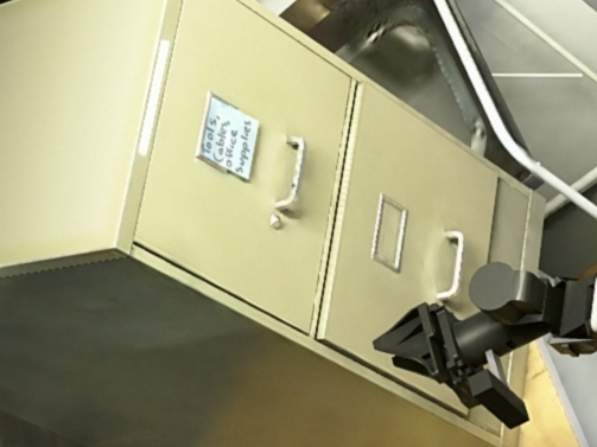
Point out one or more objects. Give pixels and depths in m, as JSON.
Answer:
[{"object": "paper note", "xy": [229, 151], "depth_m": 2.150}]

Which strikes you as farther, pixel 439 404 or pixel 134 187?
pixel 439 404

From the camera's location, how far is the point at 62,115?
215.5 centimetres

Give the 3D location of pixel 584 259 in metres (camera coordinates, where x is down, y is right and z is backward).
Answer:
(0.070, 0.567, -3.702)

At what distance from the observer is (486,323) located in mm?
2094

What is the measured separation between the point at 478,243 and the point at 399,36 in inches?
25.35

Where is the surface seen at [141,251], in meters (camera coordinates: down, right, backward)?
(0.032, -0.173, -2.026)

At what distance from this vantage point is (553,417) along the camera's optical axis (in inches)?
98.37

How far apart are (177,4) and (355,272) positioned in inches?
16.29

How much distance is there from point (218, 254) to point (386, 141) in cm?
35.3

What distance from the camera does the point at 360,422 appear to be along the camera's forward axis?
8.140ft

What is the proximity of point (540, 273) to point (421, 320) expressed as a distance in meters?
0.750

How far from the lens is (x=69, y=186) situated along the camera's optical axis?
209.1 cm

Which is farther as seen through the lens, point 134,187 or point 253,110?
point 253,110

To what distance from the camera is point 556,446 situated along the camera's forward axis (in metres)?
2.479

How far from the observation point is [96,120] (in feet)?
6.909

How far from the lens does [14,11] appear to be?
7.585ft

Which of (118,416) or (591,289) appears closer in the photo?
(591,289)
